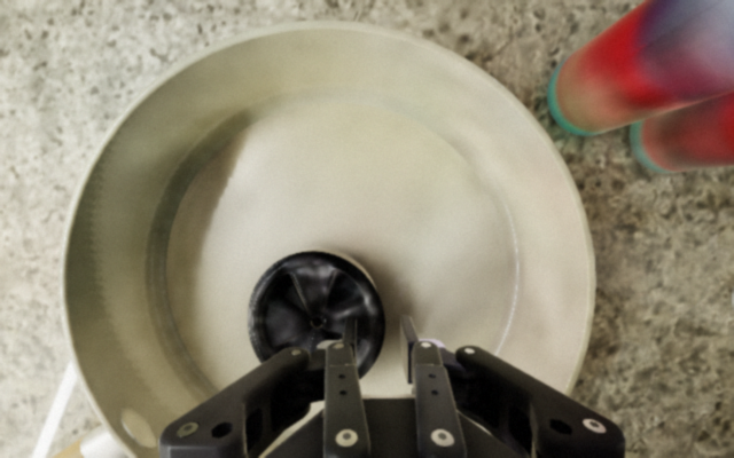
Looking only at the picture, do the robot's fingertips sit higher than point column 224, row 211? No.
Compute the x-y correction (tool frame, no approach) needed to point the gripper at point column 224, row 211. Left by 10.7 centimeters, up by 7.5 centimeters.
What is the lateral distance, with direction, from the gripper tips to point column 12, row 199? Left by 25.9 centimeters.
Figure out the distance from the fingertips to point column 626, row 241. About 19.5 centimeters.
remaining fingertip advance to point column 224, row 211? About 2.8 centimeters.
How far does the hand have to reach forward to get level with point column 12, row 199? About 3.1 centimeters.
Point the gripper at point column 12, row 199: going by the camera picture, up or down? Up.
